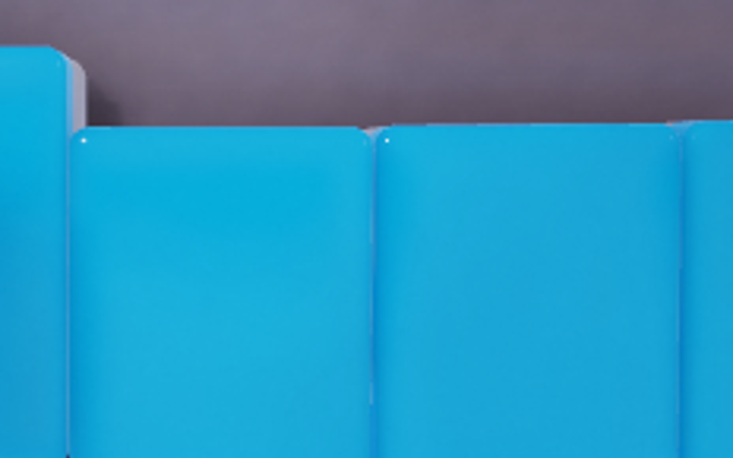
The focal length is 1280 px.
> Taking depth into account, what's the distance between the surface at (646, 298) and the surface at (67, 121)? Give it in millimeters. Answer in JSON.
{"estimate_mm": 72}
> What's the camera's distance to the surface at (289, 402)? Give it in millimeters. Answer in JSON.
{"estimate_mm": 153}
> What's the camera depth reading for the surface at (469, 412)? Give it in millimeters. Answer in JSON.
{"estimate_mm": 155}
